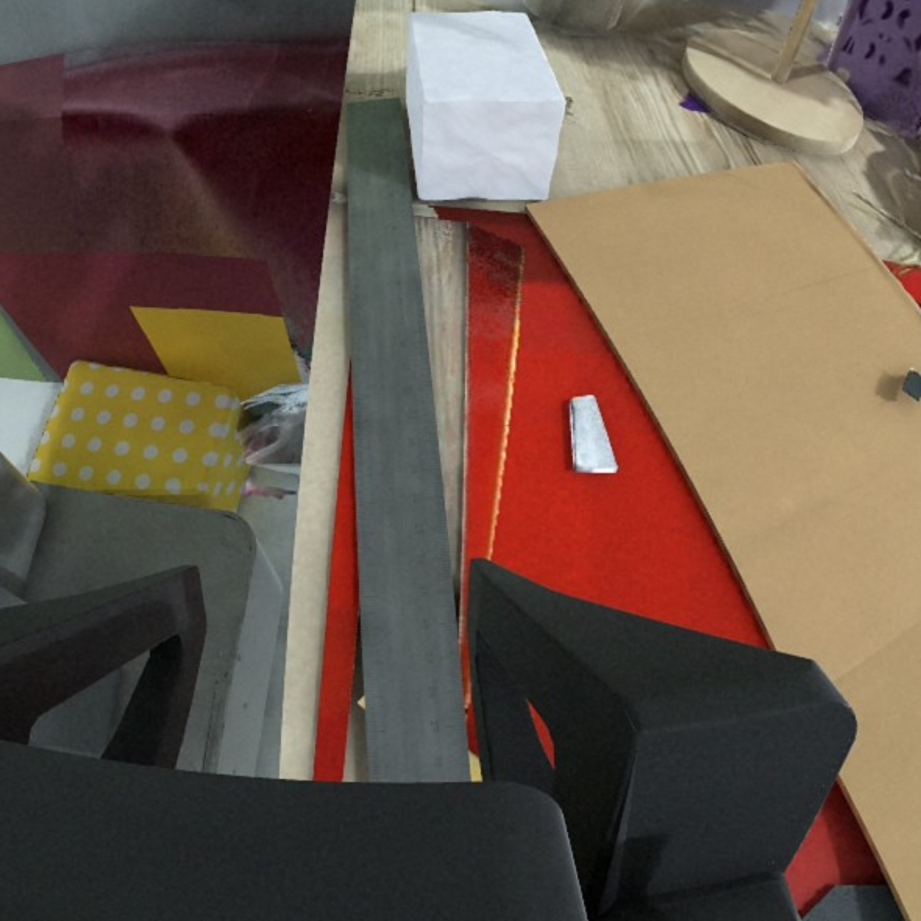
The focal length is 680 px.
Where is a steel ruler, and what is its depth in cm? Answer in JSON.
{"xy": [398, 612], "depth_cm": 19.0}
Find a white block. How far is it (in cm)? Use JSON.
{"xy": [473, 97], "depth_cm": 24.7}
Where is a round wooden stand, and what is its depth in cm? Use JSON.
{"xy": [785, 91], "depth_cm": 33.9}
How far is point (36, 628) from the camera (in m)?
0.064
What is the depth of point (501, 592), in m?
0.084
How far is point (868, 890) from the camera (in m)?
0.135
